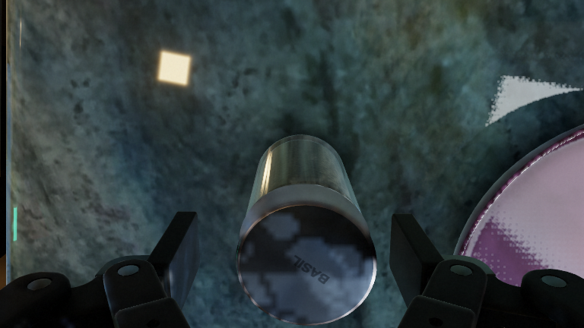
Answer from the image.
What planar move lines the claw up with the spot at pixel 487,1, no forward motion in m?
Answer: Right: 0.089 m / up: 0.081 m
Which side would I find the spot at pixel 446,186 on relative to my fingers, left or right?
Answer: Right
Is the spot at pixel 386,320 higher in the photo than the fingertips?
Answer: No
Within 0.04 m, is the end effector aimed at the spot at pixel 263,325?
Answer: No
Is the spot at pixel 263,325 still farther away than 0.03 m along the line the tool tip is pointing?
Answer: Yes
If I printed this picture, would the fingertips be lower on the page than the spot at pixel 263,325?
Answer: No
